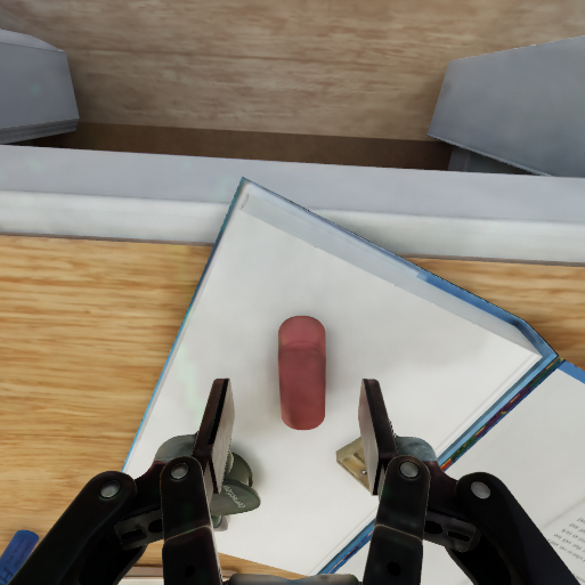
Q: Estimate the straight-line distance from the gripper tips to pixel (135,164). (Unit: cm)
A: Distance is 19.1 centimeters.
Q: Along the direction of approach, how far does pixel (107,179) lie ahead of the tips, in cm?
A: Approx. 9.7 centimeters.
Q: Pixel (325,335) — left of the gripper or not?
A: no
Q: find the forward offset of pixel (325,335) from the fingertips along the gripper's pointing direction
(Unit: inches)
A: I'd say 0.7 inches.
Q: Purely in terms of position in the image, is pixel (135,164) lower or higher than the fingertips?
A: In the image, pixel (135,164) appears higher than the fingertips.
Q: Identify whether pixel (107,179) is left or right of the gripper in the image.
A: I'd say left.
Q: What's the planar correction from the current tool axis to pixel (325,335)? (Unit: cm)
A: Go 1.3 centimeters to the right and 1.6 centimeters up.
